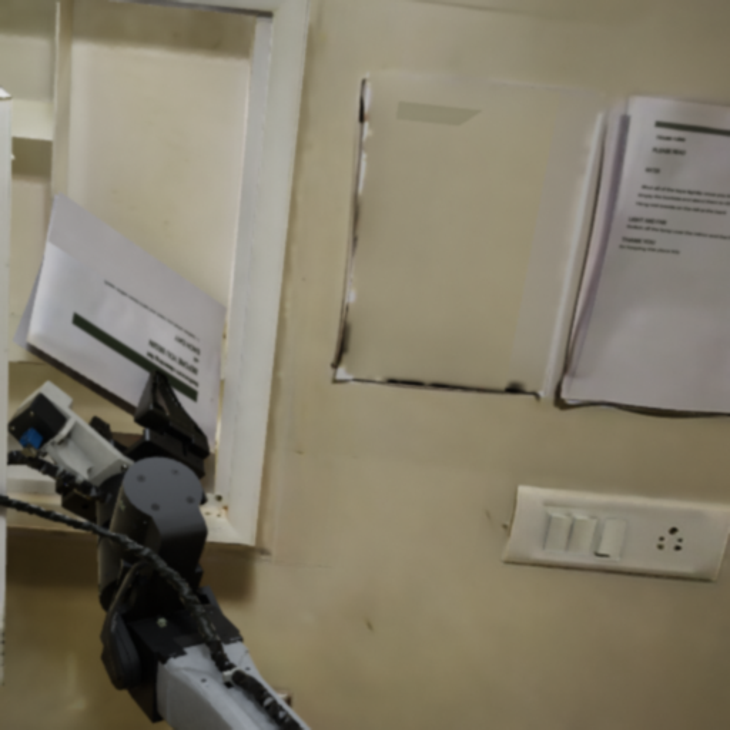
Compute the norm of the vector from the white wall switch plate at column 670, row 528 to the flat strip at column 418, row 111. Report lengths in cm. Tell me briefly. ~49 cm
Would you say the printed paper sheet at column 120, row 328 sits under 200 cm away from the camera? yes
Tell me the distance between the camera and the rocker switch at column 559, row 523. Report lengths in cm. Answer in a sentence. I'd say 155 cm.
i need the depth for the flat strip at column 418, row 111
Report lengths in cm. Answer in a sentence. I'd estimate 137 cm.
please estimate depth for the white wall switch plate at column 670, row 528
Report lengths in cm. Tell me briefly. Around 157 cm.
Range to point column 80, row 198? Report lengths in cm. Answer in a sentence. It's roughly 140 cm from the lens.
the depth at point column 720, row 201? Report lengths in cm. Tell me briefly. Close to 141 cm.
